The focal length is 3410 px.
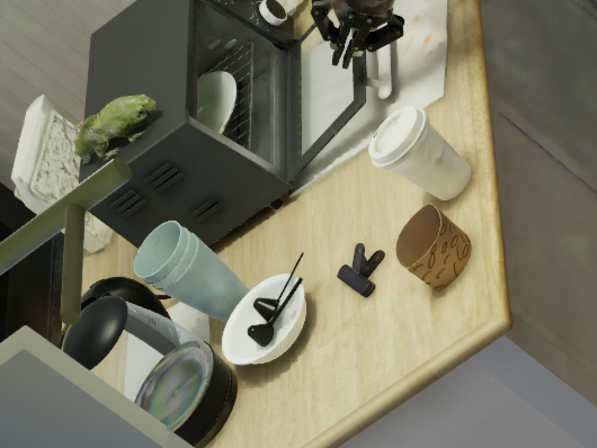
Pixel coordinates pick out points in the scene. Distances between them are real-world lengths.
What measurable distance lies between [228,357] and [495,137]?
1.497ft

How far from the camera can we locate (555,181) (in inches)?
180.20

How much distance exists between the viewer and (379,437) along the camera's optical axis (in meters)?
4.302

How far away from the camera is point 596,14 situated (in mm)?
5019

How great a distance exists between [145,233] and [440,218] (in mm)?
595

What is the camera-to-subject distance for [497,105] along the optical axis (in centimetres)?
456.2

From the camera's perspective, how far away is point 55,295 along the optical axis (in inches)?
254.04

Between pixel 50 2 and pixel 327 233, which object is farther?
pixel 50 2

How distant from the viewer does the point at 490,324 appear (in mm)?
4160

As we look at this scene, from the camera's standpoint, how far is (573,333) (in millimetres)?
4357

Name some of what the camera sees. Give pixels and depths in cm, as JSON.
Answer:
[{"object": "green dinosaur toy", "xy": [125, 112], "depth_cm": 460.0}, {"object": "brown coffee sleeve", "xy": [442, 245], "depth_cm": 424.0}, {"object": "stacked blue-green plastic cups", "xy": [206, 280], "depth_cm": 451.5}, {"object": "paper cup", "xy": [440, 161], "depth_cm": 433.3}, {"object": "white lid", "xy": [407, 126], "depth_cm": 431.5}]

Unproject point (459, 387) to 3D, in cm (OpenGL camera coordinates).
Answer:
(20.0, -20.4, -424.6)

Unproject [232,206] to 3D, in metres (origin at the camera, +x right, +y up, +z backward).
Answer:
(-0.090, 0.024, -4.663)

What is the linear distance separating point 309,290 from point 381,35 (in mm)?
352

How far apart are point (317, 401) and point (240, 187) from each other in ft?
1.376

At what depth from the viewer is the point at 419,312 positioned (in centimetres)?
428.3

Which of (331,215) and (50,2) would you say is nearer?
(331,215)

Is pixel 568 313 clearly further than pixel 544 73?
No
